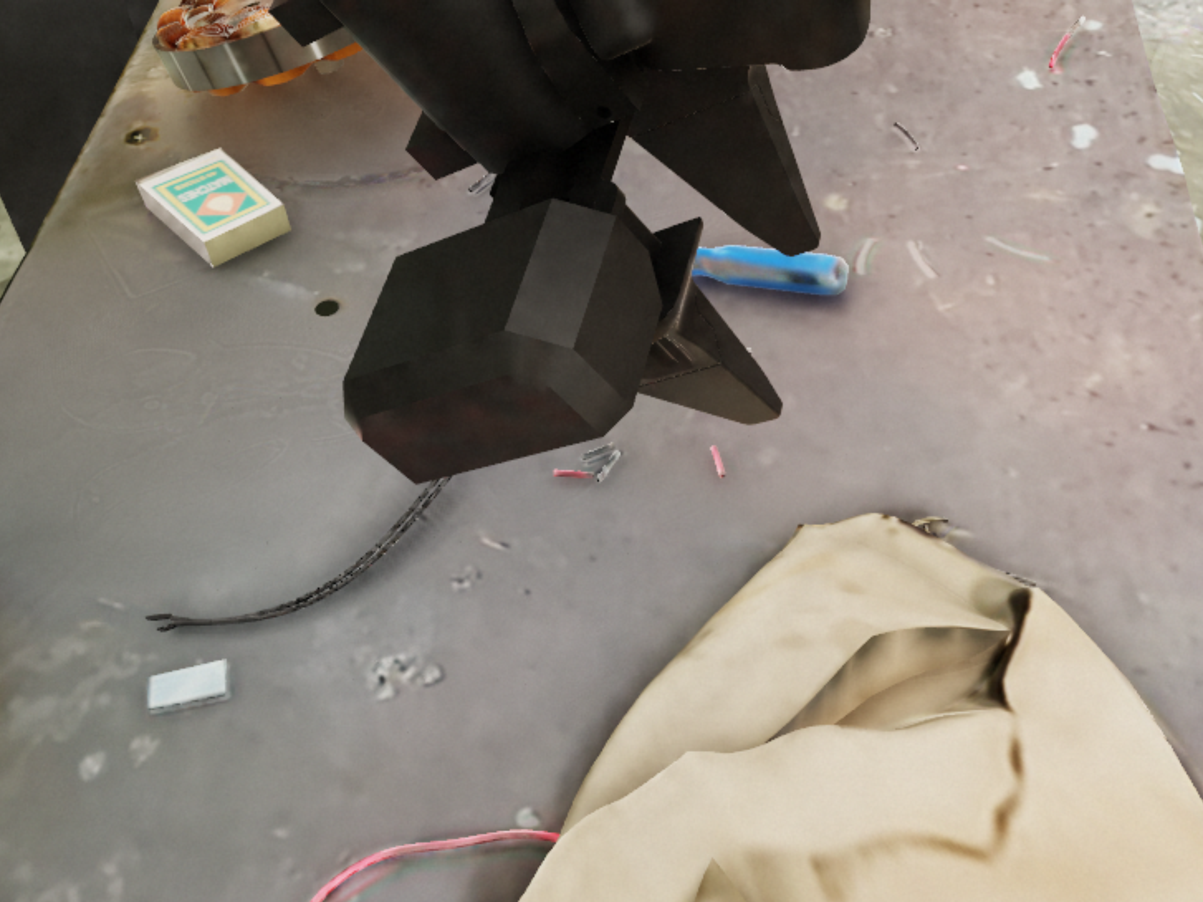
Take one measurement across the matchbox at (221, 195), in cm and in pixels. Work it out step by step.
Physical size ≈ 3.7 cm
Endpoints: (182, 239), (244, 170)
Size in pixels = √((244 - 182)² + (239 - 170)²) = 93 px
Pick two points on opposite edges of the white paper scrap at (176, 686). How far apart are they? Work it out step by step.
Physical size ≈ 2.3 cm
Endpoints: (147, 692), (226, 677)
Size in pixels = √((226 - 147)² + (692 - 677)²) = 80 px
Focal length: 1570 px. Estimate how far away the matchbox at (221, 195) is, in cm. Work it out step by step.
Distance from the camera = focal length · physical size / size in pixels = 1570 · 3.7 / 93 = 62.5 cm
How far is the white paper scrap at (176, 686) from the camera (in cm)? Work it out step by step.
Distance from the camera = focal length · physical size / size in pixels = 1570 · 2.3 / 80 = 45.1 cm
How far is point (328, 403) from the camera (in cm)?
54.0
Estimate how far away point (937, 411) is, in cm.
53.1
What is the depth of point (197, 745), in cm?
44.8
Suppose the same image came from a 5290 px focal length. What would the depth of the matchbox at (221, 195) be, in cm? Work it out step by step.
Distance from the camera = focal length · physical size / size in pixels = 5290 · 3.7 / 93 = 210.5 cm
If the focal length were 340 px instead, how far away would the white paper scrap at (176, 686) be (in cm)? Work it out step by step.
Distance from the camera = focal length · physical size / size in pixels = 340 · 2.3 / 80 = 9.8 cm
